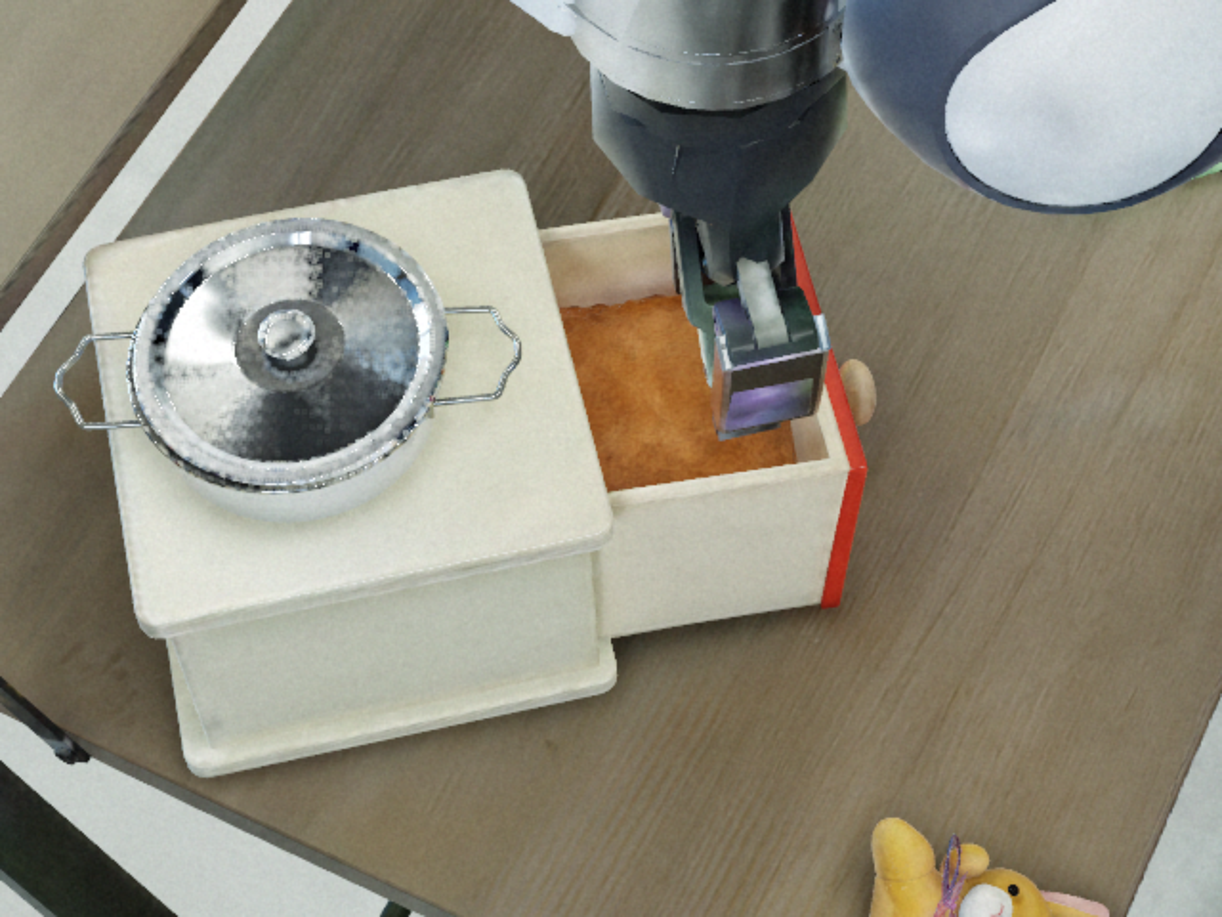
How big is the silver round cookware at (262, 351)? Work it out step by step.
True size ~ 9.8 cm
Edge pixels: (133, 351), (448, 351)
Apparent size = 448 - 133 = 315 px
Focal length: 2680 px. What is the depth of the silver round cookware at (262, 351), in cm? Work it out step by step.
Distance = focal length * true size / apparent size = 2680 * 9.8 / 315 = 83.4 cm
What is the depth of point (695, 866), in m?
0.888
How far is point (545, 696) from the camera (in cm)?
91.3
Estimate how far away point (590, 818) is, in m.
0.898
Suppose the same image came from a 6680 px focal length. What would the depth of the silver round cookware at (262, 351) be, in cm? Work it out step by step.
Distance = focal length * true size / apparent size = 6680 * 9.8 / 315 = 207.8 cm
